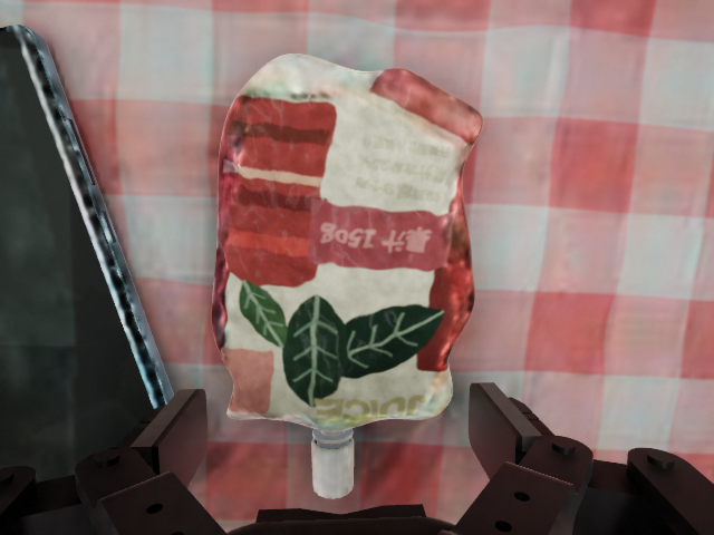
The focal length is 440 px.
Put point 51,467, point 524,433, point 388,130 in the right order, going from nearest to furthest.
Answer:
1. point 524,433
2. point 388,130
3. point 51,467

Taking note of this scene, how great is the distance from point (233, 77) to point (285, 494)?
154mm

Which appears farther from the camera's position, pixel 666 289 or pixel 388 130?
pixel 666 289

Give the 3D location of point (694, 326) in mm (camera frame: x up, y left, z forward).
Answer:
(-22, -129, 167)

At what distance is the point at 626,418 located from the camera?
0.171m

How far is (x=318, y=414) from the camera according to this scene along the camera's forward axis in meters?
0.145

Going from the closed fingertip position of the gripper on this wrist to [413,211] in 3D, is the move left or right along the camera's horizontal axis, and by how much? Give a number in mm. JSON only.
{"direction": "right", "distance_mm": 23}

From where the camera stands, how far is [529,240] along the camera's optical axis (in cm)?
16.1

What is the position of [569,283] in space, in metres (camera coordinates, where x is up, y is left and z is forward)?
(-0.006, -0.079, 0.163)

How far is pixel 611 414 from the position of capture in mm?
170

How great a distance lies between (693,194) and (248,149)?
15.9 cm

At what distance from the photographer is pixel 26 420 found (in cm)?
15.1

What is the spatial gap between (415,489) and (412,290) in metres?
0.085

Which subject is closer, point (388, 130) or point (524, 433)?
point (524, 433)

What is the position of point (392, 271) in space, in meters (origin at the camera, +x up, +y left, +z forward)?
(-0.001, -0.011, 0.137)

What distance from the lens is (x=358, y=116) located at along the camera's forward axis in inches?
5.07

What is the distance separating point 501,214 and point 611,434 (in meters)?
0.097

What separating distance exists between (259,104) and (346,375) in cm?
8.8

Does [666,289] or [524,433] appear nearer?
[524,433]

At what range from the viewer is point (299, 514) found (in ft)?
0.266

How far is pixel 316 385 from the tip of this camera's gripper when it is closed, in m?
0.013

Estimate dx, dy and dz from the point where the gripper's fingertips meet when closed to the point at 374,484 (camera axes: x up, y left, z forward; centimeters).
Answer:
(-3.7, -1.3, 2.1)

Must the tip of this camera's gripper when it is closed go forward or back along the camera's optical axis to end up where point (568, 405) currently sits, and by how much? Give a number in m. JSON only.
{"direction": "forward", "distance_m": 0.020}

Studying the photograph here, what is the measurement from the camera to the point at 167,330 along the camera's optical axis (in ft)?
0.523

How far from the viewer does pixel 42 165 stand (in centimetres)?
14.1

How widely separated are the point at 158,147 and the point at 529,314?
0.146 metres

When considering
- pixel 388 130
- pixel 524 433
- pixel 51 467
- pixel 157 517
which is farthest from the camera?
pixel 51 467
